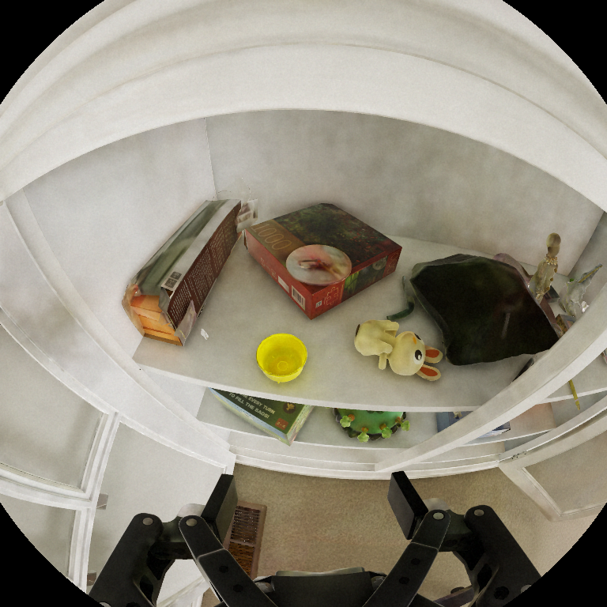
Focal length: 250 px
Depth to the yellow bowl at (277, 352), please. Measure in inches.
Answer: about 12.5 in
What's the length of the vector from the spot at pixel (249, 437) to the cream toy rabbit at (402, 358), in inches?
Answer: about 26.9 in
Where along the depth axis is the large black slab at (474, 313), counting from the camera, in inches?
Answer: about 11.3 in
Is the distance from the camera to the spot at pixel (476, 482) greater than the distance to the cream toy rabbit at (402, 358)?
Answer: yes
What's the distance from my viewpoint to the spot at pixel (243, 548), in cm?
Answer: about 54.6 cm
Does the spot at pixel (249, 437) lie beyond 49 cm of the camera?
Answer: yes
